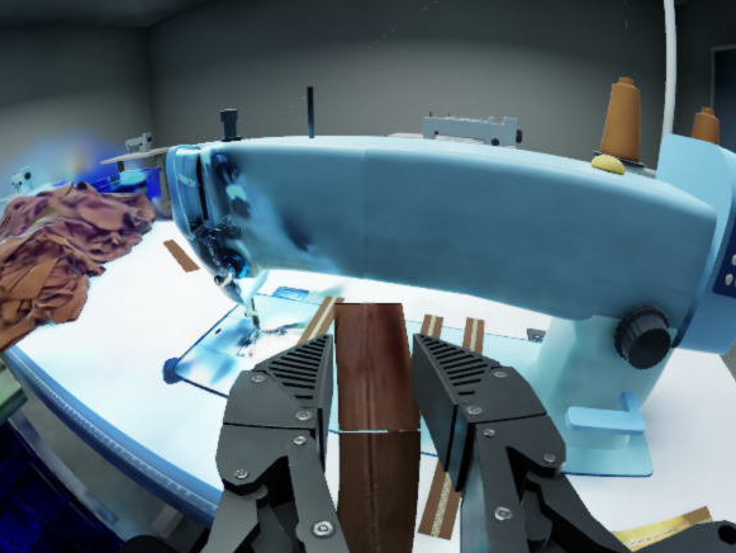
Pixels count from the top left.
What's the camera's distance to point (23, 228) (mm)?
474mm
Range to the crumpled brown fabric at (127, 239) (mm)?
610mm
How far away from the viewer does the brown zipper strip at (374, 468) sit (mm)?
131mm
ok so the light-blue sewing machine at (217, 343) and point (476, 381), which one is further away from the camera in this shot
the light-blue sewing machine at (217, 343)
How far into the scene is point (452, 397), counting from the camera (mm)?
93mm
